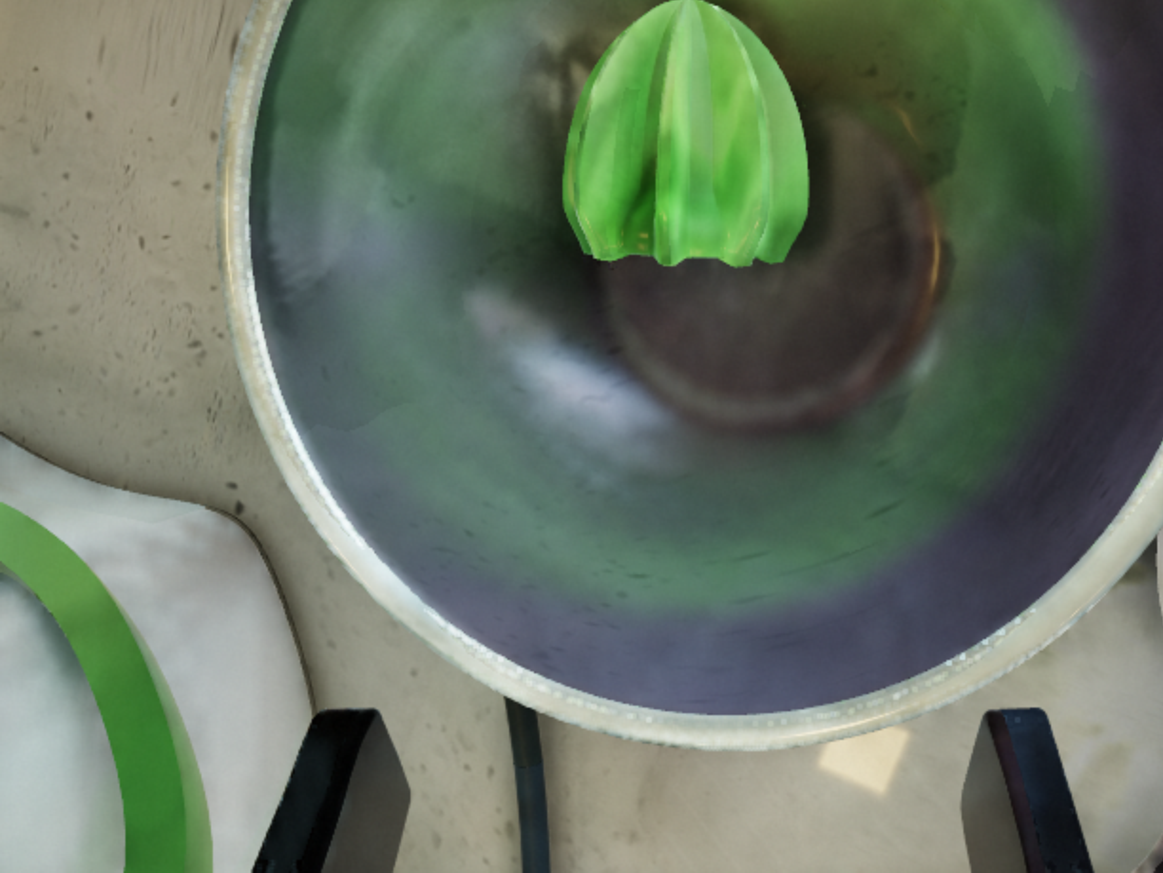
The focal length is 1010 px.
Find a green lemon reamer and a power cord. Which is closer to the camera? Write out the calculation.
Green lemon reamer: pixel (645, 156), depth ~ 22.2 cm
Power cord: pixel (523, 737), depth ~ 28.4 cm
Depths: 22.2 < 28.4
Closer to the camera: green lemon reamer
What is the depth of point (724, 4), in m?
0.245
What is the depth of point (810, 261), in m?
0.259
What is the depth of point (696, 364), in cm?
27.0
